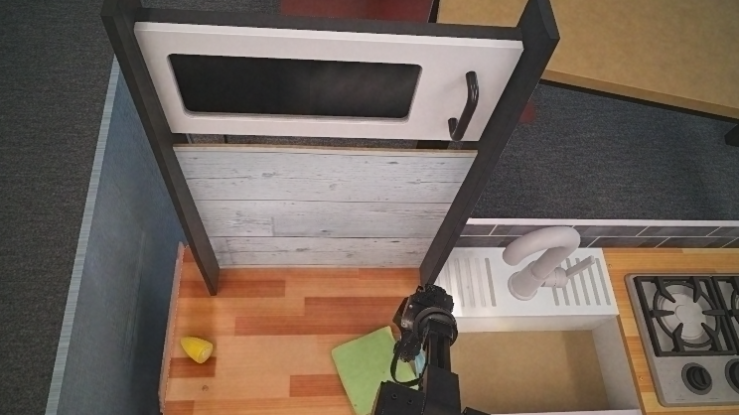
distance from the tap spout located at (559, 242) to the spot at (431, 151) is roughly 0.230 meters
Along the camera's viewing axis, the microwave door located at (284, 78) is 0.474 meters out.
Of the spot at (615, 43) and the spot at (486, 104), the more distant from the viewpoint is the spot at (615, 43).
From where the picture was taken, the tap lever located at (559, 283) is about 0.831 meters away.
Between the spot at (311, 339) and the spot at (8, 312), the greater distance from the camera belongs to the spot at (8, 312).
